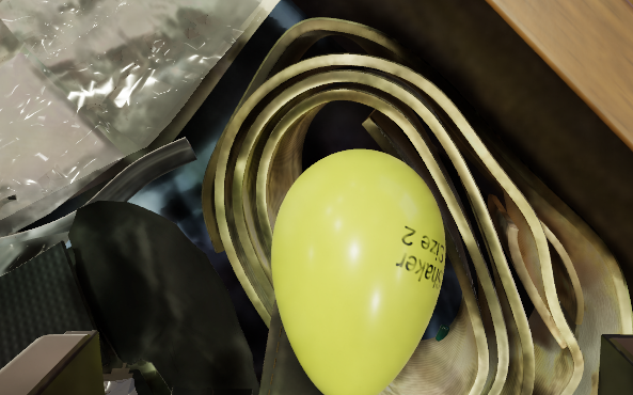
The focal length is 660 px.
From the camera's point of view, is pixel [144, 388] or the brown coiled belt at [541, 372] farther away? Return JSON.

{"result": "brown coiled belt at [541, 372]"}

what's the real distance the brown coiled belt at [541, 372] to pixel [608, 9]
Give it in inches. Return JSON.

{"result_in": 4.3}

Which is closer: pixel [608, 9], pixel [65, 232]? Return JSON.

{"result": "pixel [608, 9]"}

